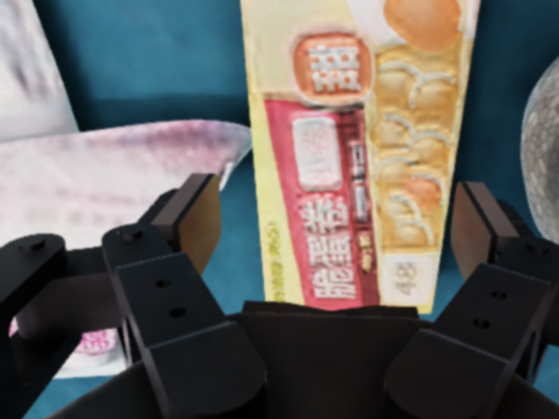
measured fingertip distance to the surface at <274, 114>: 1.6 in
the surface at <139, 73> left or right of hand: left
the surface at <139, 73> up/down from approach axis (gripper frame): up 1.2 in
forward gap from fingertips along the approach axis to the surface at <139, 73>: 2.0 in
